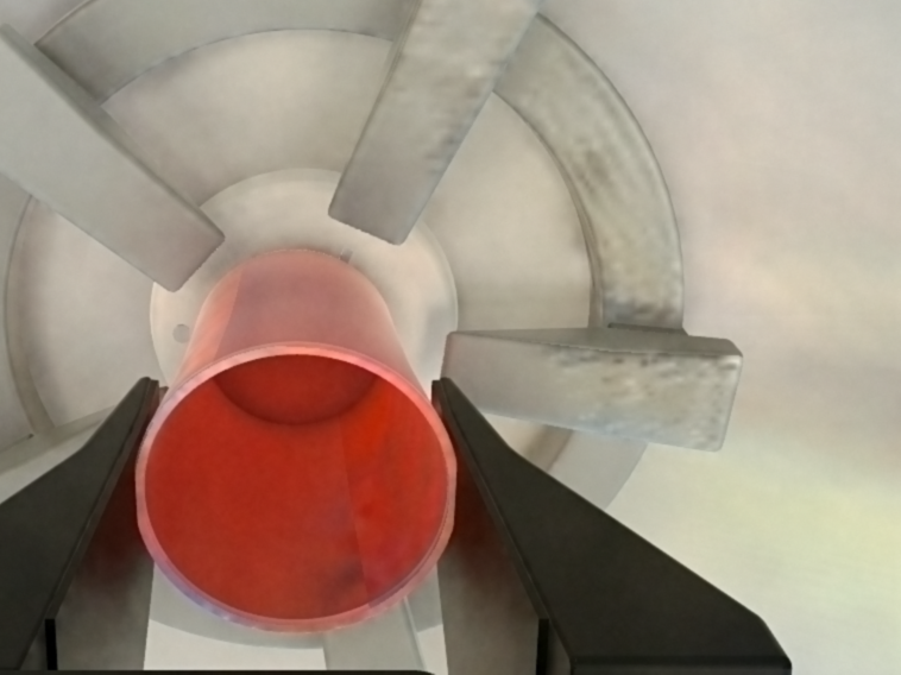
What's the minimum gripper opening that fits around the red cup?
1.6 in
